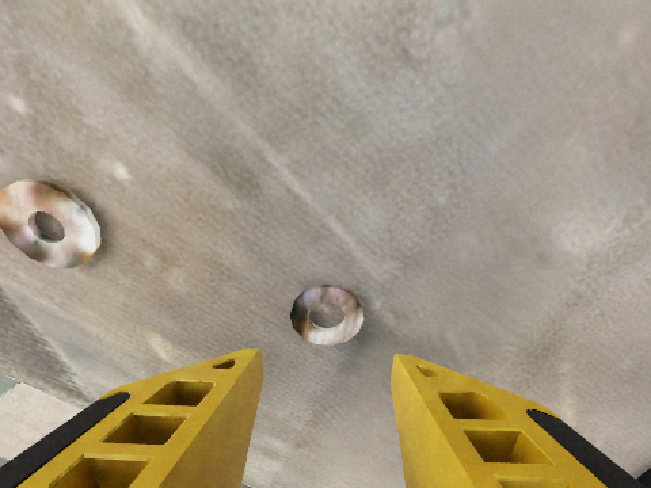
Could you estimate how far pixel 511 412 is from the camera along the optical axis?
2.34 inches

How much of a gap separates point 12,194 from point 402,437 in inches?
5.23

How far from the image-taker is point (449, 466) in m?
0.050

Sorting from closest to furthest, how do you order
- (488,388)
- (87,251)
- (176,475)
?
(176,475)
(488,388)
(87,251)

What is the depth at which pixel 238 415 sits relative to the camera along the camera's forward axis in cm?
7.3

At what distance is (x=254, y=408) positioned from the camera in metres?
0.087

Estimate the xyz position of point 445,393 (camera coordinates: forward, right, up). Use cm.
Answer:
(6.8, 2.8, -3.5)

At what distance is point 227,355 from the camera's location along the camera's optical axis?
0.274 ft

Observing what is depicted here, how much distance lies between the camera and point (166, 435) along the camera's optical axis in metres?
0.060

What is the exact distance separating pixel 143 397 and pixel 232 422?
0.020 metres

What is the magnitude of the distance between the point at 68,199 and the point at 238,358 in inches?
2.74

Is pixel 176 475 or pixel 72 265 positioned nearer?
pixel 176 475

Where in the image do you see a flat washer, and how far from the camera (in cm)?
[305,302], 10.3 cm

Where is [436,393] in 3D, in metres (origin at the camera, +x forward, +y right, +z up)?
(0.066, 0.025, -0.034)

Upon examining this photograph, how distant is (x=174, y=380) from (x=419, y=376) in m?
0.059

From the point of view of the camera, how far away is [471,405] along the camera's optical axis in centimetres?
6.9

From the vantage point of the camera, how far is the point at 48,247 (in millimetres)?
97

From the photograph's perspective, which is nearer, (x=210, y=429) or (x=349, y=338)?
(x=210, y=429)
